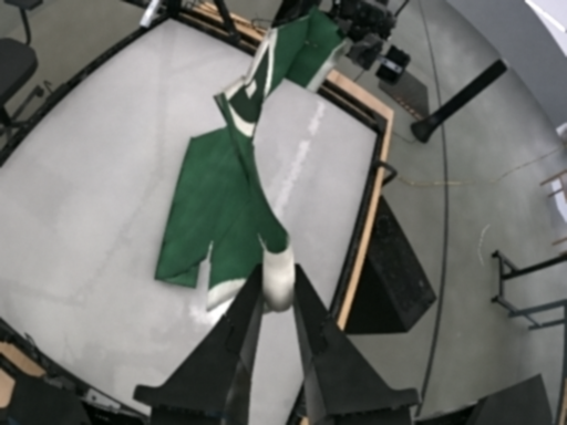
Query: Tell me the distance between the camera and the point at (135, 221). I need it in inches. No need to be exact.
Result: Around 18in.
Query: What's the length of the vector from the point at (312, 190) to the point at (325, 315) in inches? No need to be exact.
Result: Around 21in.
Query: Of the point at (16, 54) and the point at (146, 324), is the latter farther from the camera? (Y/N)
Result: N.
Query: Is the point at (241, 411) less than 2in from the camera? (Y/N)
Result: N.
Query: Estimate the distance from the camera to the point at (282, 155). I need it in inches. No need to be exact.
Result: Around 25in.
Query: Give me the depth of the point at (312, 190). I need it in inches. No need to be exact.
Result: Around 24in.
